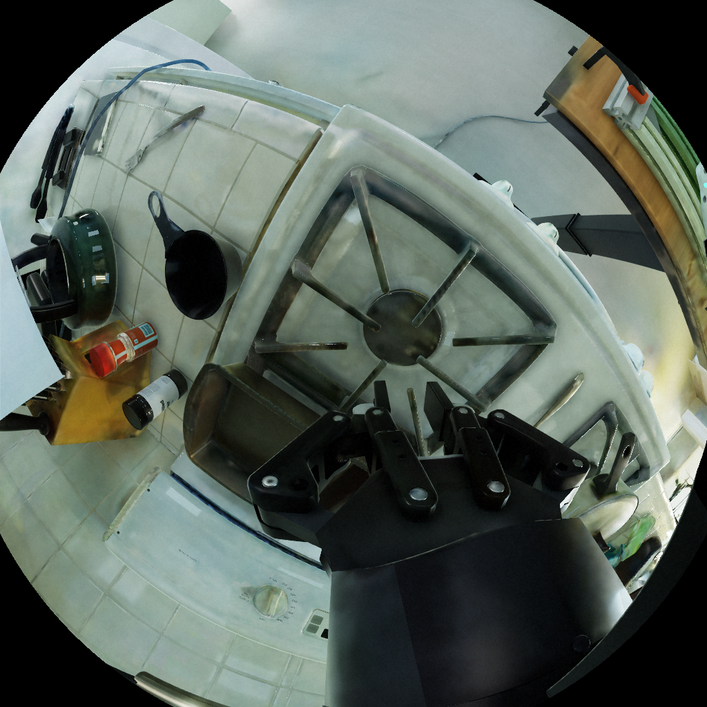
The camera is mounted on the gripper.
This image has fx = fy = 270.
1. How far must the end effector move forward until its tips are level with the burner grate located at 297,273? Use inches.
Roughly 3.6 in.
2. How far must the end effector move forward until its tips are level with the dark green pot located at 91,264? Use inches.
Roughly 4.6 in.
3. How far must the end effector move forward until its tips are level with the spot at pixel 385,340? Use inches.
Roughly 4.7 in.
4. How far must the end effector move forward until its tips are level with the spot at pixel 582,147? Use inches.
Roughly 5.0 in.
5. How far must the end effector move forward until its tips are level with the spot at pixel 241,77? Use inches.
Roughly 6.5 in.
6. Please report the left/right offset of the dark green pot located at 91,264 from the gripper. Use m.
My estimate is 0.412 m left.
